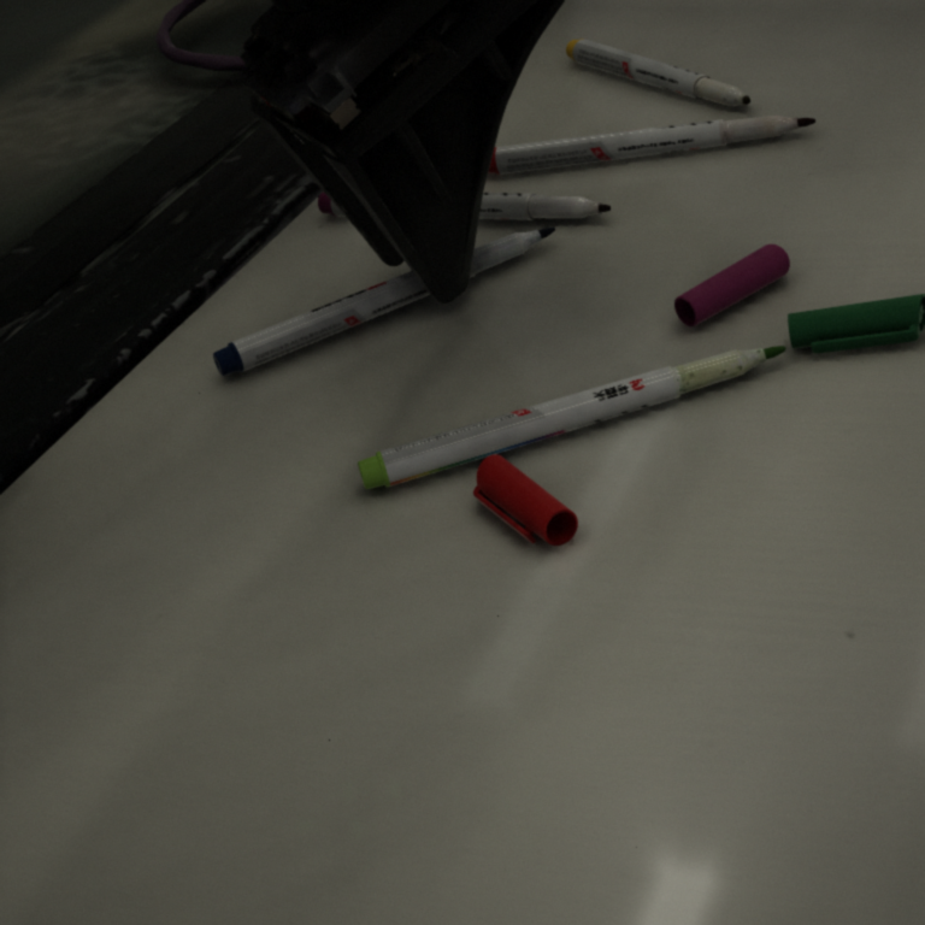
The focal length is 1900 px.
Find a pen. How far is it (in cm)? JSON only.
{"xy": [393, 296], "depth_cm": 67.8}
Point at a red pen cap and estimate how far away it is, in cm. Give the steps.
Location: (541, 508)
Edge pixels: (508, 523), (538, 485)
Size in pixels = √((538 − 508)² + (523 − 485)²) = 48 px
Real size ≈ 1.4 cm
Depth = focal length × real size ÷ size in pixels = 1900 × 1.4 ÷ 48 = 55.4 cm
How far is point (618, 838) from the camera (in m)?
0.42
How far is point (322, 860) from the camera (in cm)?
43.5
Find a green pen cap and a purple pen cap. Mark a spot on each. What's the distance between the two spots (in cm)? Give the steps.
Green pen cap: pixel (849, 322), depth ≈ 57.8 cm
Purple pen cap: pixel (764, 270), depth ≈ 62.4 cm
Gap across the image ≈ 2.8 cm
Depth gap = 62.4 − 57.8 = 4.6 cm
Total distance = √(gap across the image² + depth gap²) = √(2.8² + 4.6²) = 5.4 cm
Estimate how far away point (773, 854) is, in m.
0.40
